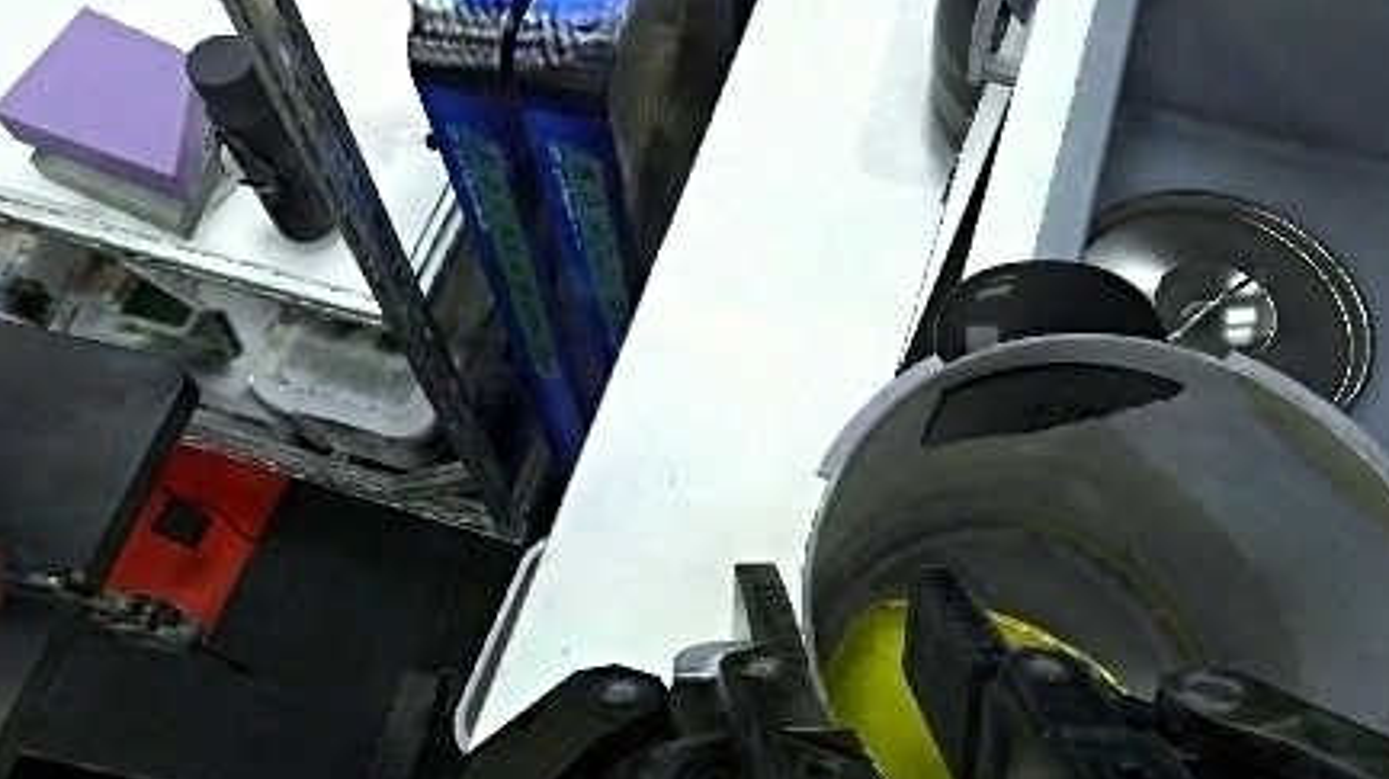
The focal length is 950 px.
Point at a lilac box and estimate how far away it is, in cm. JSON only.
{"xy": [133, 107], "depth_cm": 110.2}
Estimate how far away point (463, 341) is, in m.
1.533
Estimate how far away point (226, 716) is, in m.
1.658
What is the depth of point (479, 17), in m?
0.884
